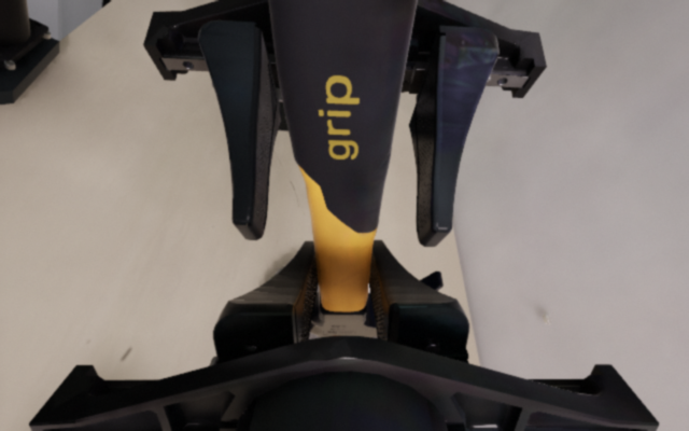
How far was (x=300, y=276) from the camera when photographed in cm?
13.7

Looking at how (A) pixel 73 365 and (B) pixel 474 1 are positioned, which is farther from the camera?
(B) pixel 474 1

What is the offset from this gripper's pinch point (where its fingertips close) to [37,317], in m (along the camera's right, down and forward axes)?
(-0.259, 0.064, 0.124)

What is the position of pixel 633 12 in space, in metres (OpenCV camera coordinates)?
(0.447, -0.314, 0.555)

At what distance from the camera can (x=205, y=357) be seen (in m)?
0.355

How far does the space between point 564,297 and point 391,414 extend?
1.640 ft

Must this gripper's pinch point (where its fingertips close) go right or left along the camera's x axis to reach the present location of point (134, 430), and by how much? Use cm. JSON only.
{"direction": "left", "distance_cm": 5.8}

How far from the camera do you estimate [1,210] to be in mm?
331

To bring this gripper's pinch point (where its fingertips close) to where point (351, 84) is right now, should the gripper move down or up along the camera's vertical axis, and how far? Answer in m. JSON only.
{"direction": "up", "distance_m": 0.051}

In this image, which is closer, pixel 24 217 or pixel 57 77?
pixel 24 217

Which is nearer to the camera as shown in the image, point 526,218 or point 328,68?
point 328,68

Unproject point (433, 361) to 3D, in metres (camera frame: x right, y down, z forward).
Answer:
(0.022, 0.036, 0.089)

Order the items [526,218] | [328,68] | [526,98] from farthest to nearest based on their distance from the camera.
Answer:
[526,98]
[526,218]
[328,68]

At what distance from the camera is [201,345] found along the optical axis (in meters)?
0.359

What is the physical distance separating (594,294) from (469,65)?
0.447 metres

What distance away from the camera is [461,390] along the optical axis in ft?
0.284

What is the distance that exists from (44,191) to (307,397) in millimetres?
410

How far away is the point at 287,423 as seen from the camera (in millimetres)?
76

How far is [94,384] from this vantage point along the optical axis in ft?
0.340

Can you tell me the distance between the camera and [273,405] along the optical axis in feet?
0.270

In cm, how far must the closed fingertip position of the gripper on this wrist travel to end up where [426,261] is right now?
47.3

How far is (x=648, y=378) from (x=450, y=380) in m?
0.431

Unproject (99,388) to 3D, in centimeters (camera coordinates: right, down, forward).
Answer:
(-7.1, 5.0, 10.4)

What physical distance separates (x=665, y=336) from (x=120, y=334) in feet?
1.783

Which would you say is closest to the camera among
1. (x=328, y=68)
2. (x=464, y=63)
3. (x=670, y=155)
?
(x=328, y=68)

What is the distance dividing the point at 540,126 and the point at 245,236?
650 millimetres

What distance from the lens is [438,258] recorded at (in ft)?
2.131
